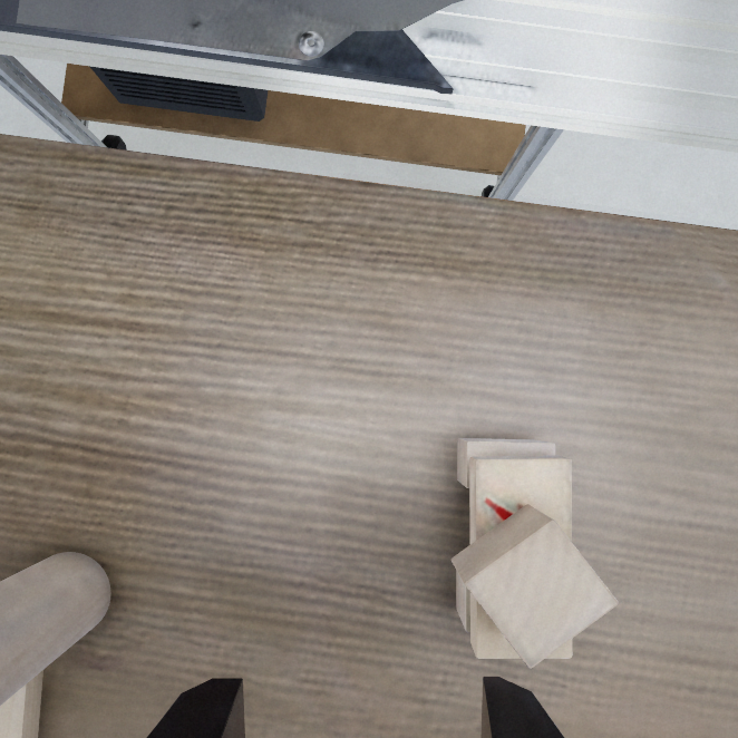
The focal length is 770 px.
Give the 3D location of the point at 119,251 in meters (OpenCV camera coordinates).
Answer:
(-0.090, -0.043, 0.282)

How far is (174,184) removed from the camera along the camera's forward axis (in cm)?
28.3

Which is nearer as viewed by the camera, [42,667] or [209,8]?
[42,667]

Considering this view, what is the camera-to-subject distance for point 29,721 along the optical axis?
0.871ft

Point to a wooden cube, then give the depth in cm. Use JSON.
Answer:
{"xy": [547, 595], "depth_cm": 20.1}

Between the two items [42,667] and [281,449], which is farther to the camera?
[281,449]

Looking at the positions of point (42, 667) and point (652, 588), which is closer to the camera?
point (42, 667)

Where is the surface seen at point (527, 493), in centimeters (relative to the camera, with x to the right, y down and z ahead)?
(4.8, 3.8, 23.4)

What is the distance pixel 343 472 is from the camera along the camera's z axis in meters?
0.279

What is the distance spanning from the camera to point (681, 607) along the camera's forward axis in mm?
277

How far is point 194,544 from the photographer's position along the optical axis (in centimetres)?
27.7

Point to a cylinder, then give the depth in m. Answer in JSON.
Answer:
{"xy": [41, 619], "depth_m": 0.221}

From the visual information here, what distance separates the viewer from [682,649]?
0.906 ft

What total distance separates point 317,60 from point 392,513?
0.533 feet

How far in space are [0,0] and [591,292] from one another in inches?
9.18

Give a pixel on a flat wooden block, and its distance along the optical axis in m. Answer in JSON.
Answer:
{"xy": [487, 496], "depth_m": 0.234}

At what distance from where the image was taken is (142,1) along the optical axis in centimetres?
27.4

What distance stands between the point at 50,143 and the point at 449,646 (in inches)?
9.14

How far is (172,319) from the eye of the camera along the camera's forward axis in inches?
11.06

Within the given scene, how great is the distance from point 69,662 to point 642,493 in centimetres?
21.5
